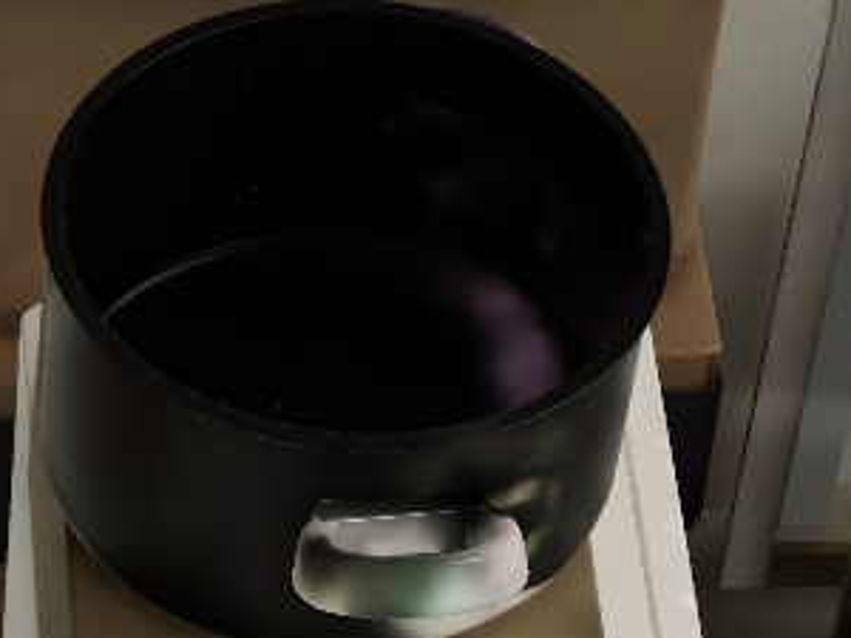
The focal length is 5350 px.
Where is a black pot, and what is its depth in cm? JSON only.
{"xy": [503, 293], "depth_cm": 233.8}
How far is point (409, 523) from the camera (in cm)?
212.4
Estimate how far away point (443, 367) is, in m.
2.31
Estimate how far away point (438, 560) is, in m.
2.07
